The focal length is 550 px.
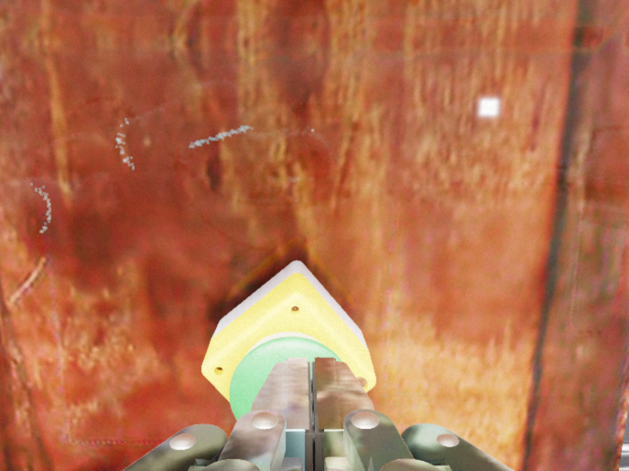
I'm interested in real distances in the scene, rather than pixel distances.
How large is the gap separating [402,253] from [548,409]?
0.490 feet

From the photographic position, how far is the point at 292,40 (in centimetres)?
31.8

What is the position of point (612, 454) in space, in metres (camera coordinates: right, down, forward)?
(0.204, 0.150, 0.382)

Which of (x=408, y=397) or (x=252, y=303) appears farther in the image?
(x=408, y=397)

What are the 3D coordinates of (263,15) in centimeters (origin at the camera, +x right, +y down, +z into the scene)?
(-2.9, -12.5, 31.4)

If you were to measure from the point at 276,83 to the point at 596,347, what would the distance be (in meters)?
0.27

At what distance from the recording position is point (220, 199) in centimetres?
33.6

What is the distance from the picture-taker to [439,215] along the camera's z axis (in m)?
0.34

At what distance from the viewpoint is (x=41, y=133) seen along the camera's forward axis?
0.32 m

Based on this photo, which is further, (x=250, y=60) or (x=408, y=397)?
(x=408, y=397)

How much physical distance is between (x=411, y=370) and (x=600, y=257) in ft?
0.45

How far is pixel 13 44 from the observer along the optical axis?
313mm

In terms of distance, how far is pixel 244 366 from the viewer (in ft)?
0.87

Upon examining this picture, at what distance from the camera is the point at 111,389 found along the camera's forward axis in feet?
1.19

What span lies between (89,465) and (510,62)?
37.5 centimetres

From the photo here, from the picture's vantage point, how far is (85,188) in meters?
0.33

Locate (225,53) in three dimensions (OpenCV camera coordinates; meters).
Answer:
(-0.051, -0.105, 0.318)

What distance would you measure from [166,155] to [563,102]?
237 mm

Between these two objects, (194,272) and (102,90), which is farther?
(194,272)

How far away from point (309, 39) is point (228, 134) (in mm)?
71

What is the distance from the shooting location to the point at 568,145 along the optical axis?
33.5 cm
